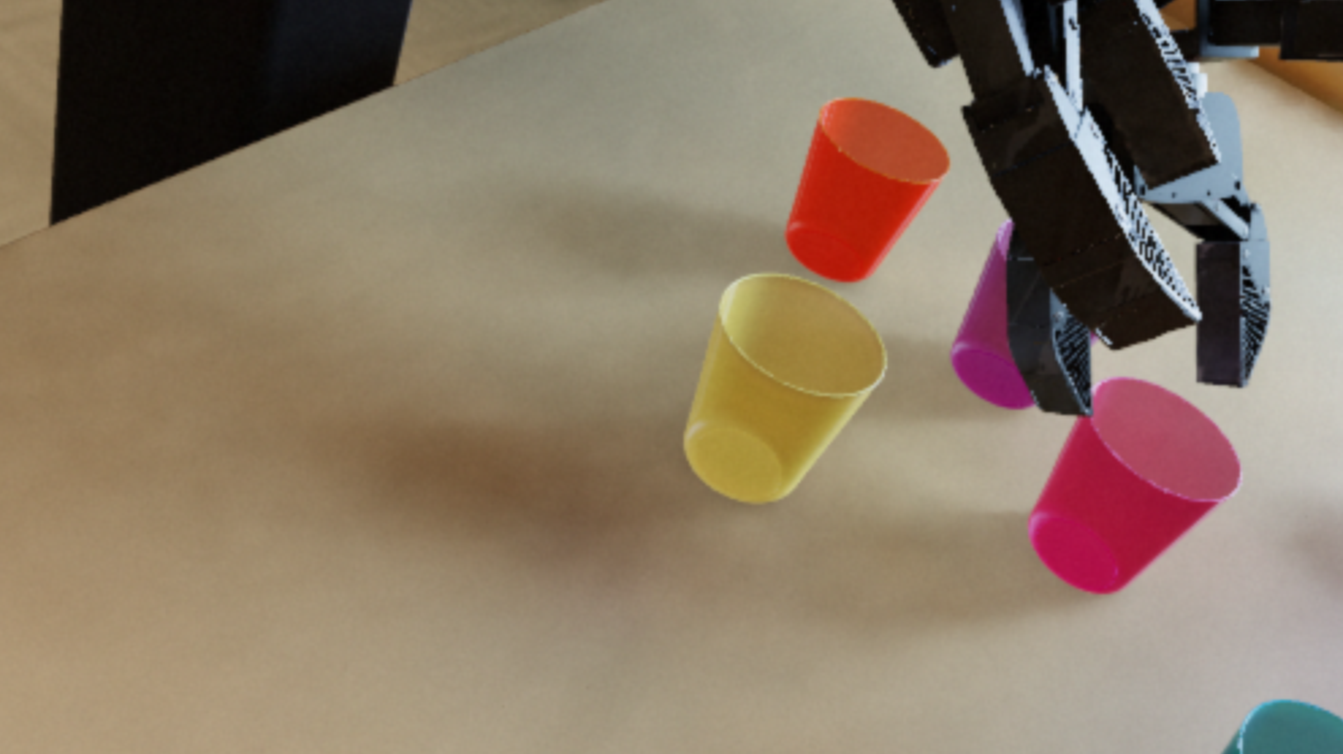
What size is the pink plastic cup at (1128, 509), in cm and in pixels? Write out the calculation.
True size ≈ 10.4 cm
Edge pixels: (1087, 592), (1184, 399)
Apparent size = √((1184 − 1087)² + (592 − 399)²) = 216 px
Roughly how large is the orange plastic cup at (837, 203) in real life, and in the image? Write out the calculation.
True size ≈ 10.4 cm
Edge pixels: (795, 260), (904, 114)
Apparent size = √((904 − 795)² + (260 − 114)²) = 182 px
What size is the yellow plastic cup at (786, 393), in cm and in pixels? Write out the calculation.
True size ≈ 10.3 cm
Edge pixels: (757, 503), (816, 283)
Apparent size = √((816 − 757)² + (503 − 283)²) = 228 px
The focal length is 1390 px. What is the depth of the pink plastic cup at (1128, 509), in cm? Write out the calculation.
Distance from the camera = focal length × true size / apparent size = 1390 × 10.4 / 216 = 66.9 cm
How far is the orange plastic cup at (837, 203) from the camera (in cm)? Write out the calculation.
Distance from the camera = focal length × true size / apparent size = 1390 × 10.4 / 182 = 79.4 cm
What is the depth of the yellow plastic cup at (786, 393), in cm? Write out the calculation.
Distance from the camera = focal length × true size / apparent size = 1390 × 10.3 / 228 = 62.8 cm
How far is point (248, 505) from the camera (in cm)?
54.0
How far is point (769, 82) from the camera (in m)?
0.951
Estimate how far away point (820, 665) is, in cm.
57.7
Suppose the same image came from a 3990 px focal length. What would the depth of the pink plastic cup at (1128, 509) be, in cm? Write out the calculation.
Distance from the camera = focal length × true size / apparent size = 3990 × 10.4 / 216 = 192.1 cm
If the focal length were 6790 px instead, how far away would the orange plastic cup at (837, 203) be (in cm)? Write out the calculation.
Distance from the camera = focal length × true size / apparent size = 6790 × 10.4 / 182 = 388.0 cm
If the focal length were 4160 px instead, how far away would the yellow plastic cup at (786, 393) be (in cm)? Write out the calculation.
Distance from the camera = focal length × true size / apparent size = 4160 × 10.3 / 228 = 187.9 cm
